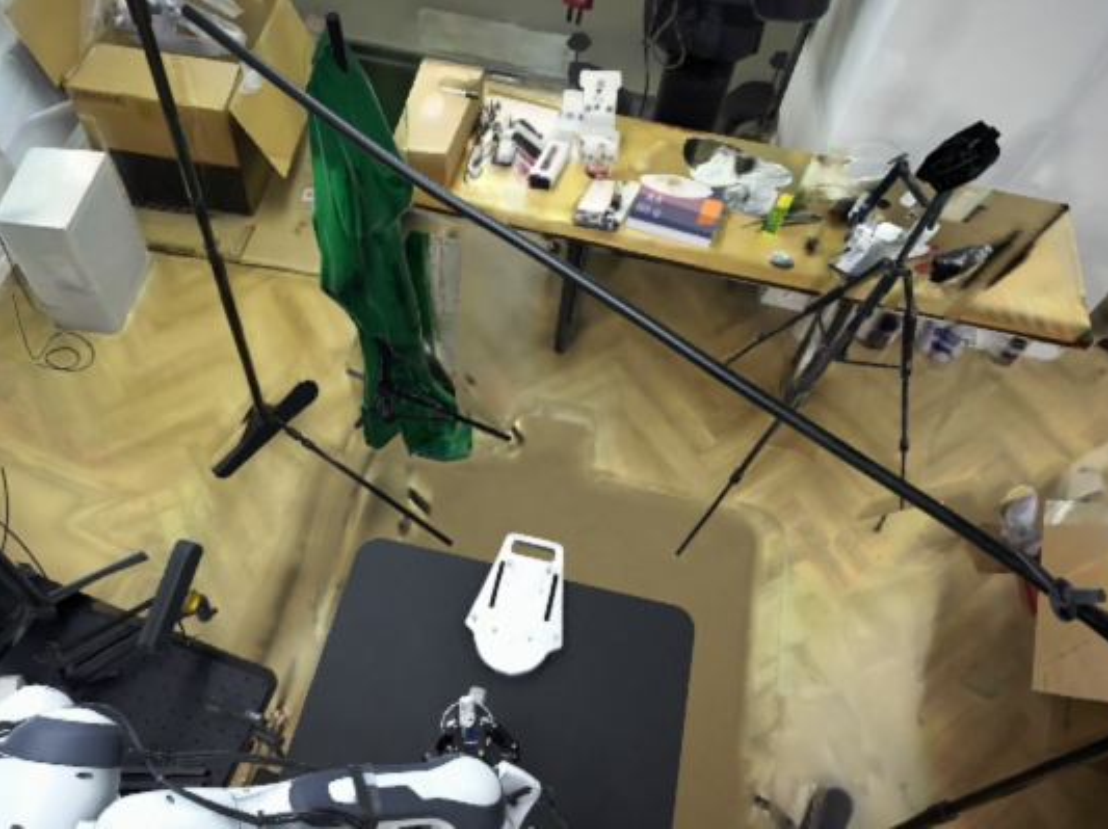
Can I get the width of the white plate at pixel (520,595) (metres)?
0.17 m
The white plate at pixel (520,595) is how far from the camera (metres)?
1.74 m
how long is the white plate at pixel (520,595) actually, not in the image
Report lengths in metres.
0.29 m
